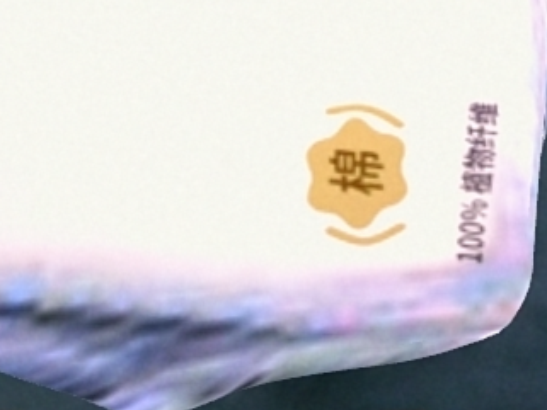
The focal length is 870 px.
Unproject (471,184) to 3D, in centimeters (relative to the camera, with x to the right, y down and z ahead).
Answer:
(2.6, -0.3, 11.7)

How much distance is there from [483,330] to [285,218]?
29 millimetres

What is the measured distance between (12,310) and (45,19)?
0.04 metres

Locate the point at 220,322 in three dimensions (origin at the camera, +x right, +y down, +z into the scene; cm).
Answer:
(-0.7, 1.5, 11.2)

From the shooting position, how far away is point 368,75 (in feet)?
0.39

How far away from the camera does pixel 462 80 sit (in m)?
0.12

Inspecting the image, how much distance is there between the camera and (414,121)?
0.387 ft

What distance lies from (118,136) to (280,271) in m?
0.03

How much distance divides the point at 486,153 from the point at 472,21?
0.02 metres

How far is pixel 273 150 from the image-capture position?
4.58 inches

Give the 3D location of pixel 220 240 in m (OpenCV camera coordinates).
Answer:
(-0.007, 0.005, 0.114)

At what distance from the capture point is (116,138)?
115 millimetres

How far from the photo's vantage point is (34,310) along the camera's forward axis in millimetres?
112

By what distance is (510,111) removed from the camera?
0.12 metres

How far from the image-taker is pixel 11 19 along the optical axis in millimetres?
117

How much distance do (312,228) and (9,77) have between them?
0.05m

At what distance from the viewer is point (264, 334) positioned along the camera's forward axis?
0.369 feet

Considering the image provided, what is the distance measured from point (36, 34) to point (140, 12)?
0.01m
